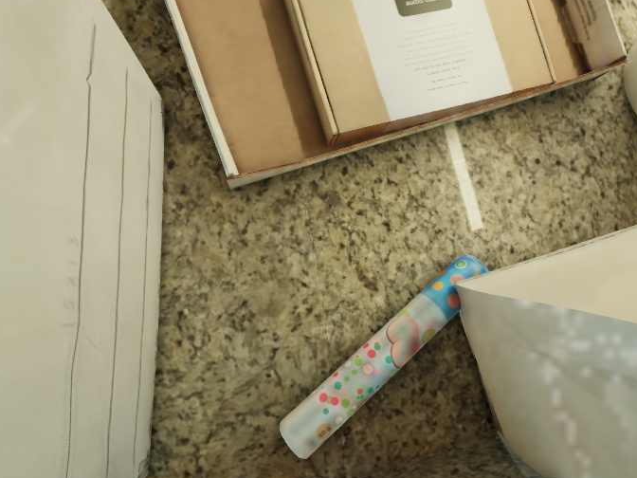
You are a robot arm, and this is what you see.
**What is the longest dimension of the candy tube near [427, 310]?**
21.9 centimeters

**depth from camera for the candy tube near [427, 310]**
29.1 centimeters

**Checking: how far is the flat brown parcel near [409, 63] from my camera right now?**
30.8 centimeters

